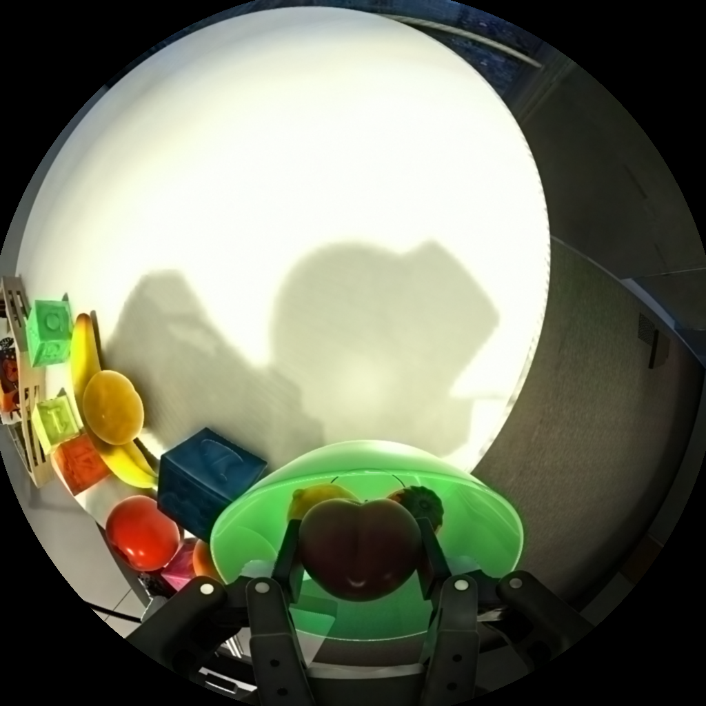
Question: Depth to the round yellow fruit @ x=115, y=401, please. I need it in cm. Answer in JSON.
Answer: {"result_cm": 12.0}

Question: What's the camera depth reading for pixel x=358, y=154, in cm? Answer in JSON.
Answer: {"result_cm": 13.9}

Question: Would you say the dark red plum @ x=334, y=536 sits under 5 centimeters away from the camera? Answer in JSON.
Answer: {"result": false}

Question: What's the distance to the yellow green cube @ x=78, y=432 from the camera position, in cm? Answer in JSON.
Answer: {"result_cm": 16.4}

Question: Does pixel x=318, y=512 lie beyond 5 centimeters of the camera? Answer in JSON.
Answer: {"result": true}

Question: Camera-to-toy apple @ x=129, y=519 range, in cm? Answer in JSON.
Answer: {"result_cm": 12.2}

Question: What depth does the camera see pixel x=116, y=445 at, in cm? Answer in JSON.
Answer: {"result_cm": 13.8}

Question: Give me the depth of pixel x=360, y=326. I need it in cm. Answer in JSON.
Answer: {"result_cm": 15.0}

